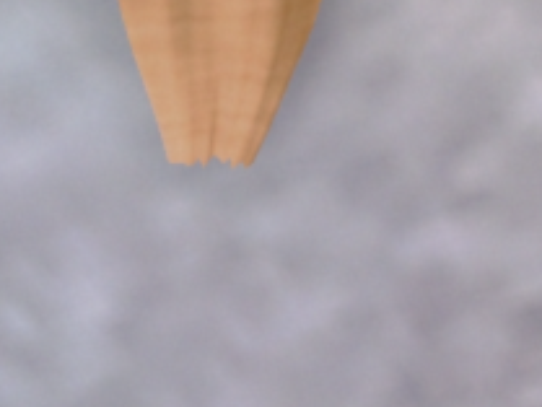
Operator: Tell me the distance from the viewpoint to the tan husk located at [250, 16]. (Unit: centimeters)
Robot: 17.6cm
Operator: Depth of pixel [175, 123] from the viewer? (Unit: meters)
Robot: 0.193m
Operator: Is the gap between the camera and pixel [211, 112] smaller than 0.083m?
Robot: No
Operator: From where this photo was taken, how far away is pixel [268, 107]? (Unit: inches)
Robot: 7.5in
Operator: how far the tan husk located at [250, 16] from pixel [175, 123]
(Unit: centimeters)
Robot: 2.5cm
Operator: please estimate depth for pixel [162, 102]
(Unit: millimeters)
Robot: 190mm
